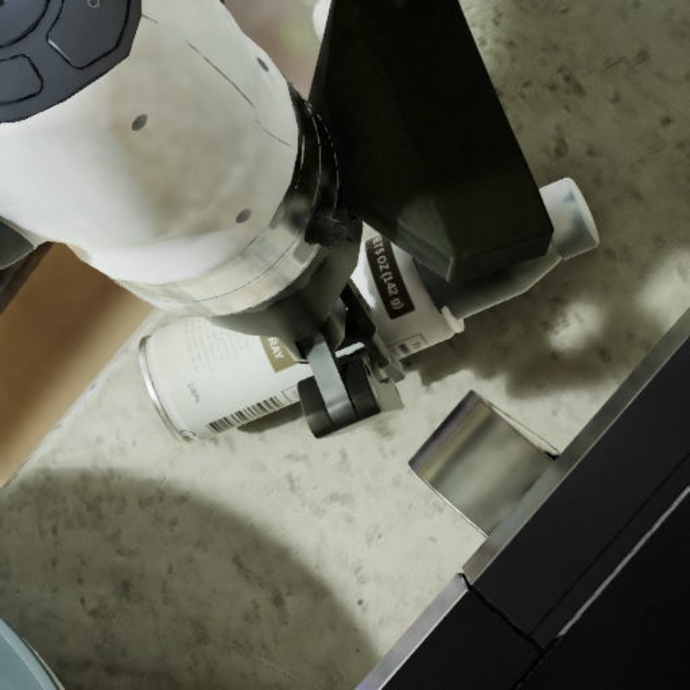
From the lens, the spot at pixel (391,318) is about 803 mm away.
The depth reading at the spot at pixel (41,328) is 1828 mm.
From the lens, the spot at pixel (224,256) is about 613 mm away.
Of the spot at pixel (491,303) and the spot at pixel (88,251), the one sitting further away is the spot at pixel (491,303).
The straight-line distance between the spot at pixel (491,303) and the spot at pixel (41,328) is 1072 mm.
